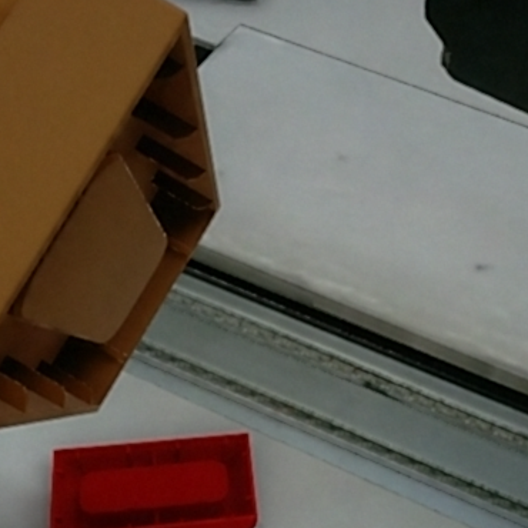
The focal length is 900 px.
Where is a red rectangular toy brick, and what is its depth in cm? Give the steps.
Location: (97, 504)
Edges: (50, 506), (255, 488)
Apparent size = sqrt((255 - 50)**2 + (506 - 488)**2) = 206 px
Physical size ~ 6.4 cm
Distance = focal length * physical size / apparent size = 900 * 6.4 / 206 = 28.0 cm
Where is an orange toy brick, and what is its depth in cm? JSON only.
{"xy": [43, 184], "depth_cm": 5.6}
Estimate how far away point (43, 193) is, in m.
0.06
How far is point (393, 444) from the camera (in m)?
0.36
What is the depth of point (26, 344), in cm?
9.9
